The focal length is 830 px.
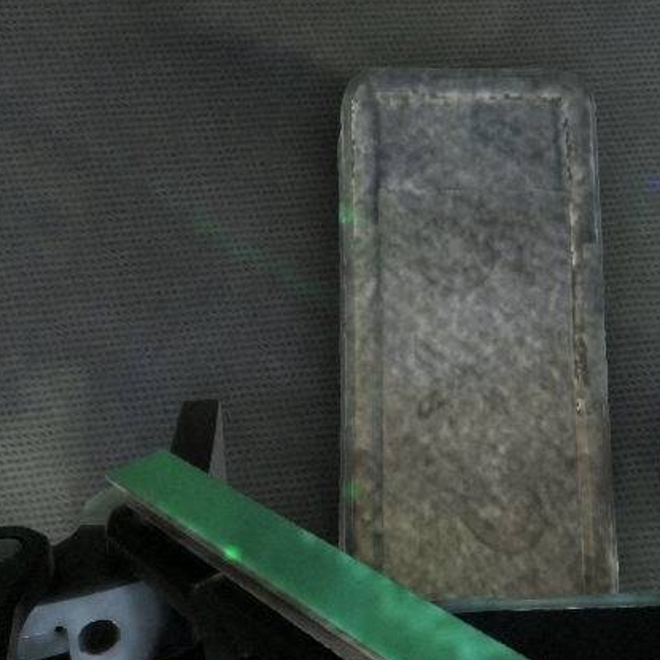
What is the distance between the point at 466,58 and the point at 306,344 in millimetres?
82

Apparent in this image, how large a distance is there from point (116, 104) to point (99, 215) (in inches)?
1.07

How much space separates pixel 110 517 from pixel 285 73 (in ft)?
0.418

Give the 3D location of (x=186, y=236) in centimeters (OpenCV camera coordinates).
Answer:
(-3.3, -2.1, 19.2)

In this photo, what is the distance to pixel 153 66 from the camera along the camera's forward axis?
7.82 inches

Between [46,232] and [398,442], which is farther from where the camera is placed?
[46,232]

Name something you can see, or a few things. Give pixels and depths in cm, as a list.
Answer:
- whiteboard eraser (441, 217): 16.7 cm

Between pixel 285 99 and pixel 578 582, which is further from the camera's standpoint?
pixel 285 99

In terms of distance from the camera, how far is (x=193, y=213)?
0.193 meters

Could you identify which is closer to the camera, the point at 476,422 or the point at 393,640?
the point at 393,640

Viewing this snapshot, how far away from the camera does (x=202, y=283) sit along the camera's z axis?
0.624 feet

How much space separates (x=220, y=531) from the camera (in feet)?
0.309

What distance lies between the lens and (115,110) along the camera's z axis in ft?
0.641

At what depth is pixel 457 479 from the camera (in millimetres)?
157

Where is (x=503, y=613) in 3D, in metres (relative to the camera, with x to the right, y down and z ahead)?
(0.020, 0.033, 0.097)

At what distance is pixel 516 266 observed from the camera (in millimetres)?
166

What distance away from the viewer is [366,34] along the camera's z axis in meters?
0.208

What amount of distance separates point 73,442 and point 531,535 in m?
0.099
